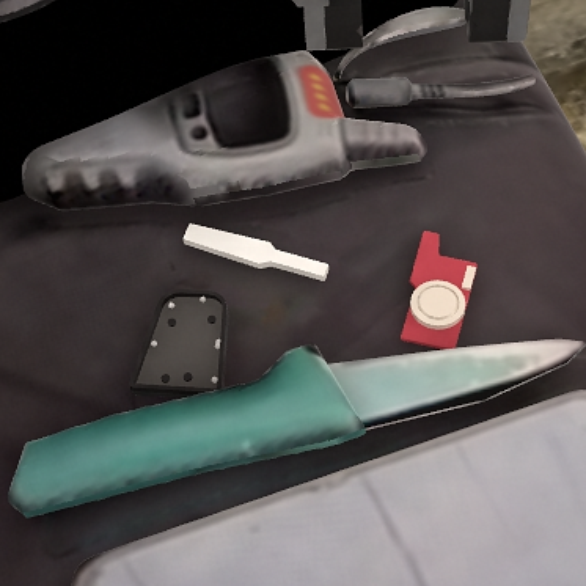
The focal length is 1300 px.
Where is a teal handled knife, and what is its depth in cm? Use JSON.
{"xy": [137, 448], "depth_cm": 38.9}
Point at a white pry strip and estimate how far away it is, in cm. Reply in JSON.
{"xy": [208, 239], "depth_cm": 44.6}
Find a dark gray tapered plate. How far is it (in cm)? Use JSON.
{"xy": [176, 322], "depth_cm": 42.6}
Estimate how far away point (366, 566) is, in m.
0.37
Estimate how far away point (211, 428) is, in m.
0.39
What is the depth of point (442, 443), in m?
0.39
